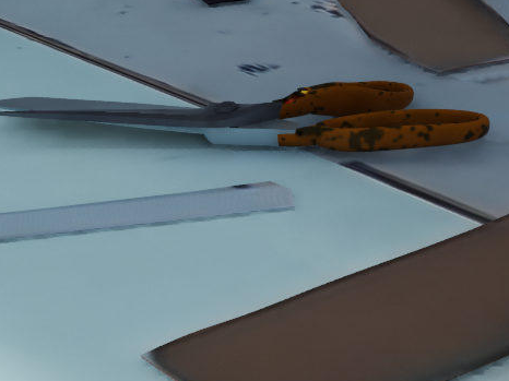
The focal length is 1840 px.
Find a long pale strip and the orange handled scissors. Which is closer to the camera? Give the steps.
Long pale strip: pixel (83, 213), depth ≈ 97.9 cm
Orange handled scissors: pixel (366, 106), depth ≈ 107.9 cm
Depths: 97.9 < 107.9
Answer: long pale strip
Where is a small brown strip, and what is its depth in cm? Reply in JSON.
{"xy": [343, 338], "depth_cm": 87.1}
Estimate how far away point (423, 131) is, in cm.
103.8
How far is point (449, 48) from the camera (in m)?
1.181
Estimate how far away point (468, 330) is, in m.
0.879
